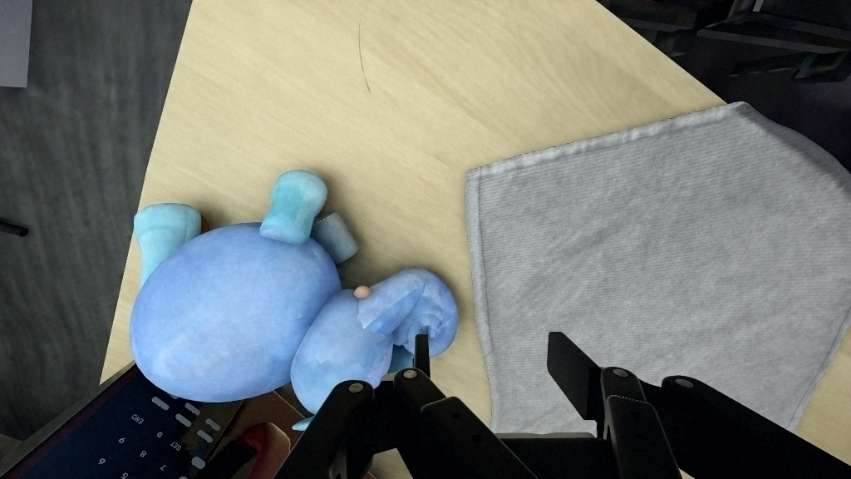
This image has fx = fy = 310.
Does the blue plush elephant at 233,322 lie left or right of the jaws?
left
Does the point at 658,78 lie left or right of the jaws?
right
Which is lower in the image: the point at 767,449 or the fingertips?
the point at 767,449
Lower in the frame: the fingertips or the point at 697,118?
the fingertips
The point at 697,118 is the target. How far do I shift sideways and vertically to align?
right: 18.5 centimeters, then up: 13.9 centimeters
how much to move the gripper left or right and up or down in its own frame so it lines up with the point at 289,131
left: 14.4 centimeters, then up: 13.2 centimeters
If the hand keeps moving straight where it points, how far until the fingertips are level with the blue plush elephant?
~3.9 centimeters
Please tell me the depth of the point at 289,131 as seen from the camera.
~26.2 centimeters
